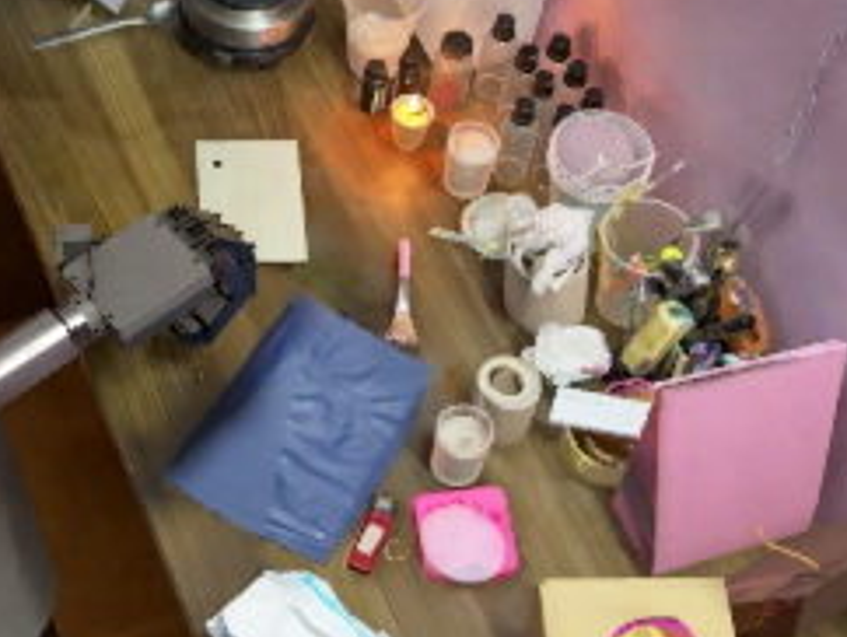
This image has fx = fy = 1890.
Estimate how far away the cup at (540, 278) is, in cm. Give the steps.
Physical size ≈ 7.8 cm
Endpoints: (504, 278), (587, 278)
Size in pixels = 587 − 504 = 83 px
Distance = focal length × physical size ÷ size in pixels = 1890 × 7.8 ÷ 83 = 177.6 cm
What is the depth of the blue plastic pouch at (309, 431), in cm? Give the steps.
Physical size ≈ 17.4 cm
Endpoints: (227, 382), (384, 476)
Size in pixels = √((384 − 227)² + (476 − 382)²) = 183 px
Distance = focal length × physical size ÷ size in pixels = 1890 × 17.4 ÷ 183 = 179.7 cm
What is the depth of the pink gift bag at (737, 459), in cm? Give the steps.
Physical size ≈ 19.0 cm
Endpoints: (616, 488), (829, 437)
Size in pixels = √((829 − 616)² + (488 − 437)²) = 219 px
Distance = focal length × physical size ÷ size in pixels = 1890 × 19.0 ÷ 219 = 164.0 cm
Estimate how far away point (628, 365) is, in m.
1.770
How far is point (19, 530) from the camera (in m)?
2.066
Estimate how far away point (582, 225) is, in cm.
180.0
